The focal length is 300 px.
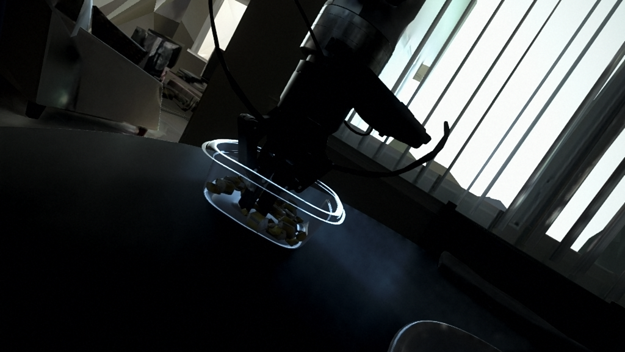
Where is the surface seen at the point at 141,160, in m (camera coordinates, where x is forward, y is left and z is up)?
(0.312, 0.180, 0.016)

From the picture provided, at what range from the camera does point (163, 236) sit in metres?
0.22

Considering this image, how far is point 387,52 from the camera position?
29.6 centimetres

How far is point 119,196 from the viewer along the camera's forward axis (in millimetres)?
232

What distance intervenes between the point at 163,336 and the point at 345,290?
19.4 cm

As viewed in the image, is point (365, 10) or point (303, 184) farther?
point (303, 184)

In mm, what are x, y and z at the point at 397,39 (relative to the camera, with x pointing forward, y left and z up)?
(300, -86, 138)

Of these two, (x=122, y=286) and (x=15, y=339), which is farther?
(x=122, y=286)

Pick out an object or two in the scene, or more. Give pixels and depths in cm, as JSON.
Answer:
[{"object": "plastic container", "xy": [272, 212], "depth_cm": 29.0}]

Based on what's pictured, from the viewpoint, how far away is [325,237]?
418 millimetres

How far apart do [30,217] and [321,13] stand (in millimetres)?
279

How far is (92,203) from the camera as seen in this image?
206 mm

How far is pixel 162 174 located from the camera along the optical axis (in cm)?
31.0

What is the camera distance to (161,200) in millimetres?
261

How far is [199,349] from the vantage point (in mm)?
150

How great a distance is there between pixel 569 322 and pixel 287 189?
0.85 metres

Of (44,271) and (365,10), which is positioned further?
(365,10)

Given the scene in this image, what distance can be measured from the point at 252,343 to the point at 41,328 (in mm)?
98
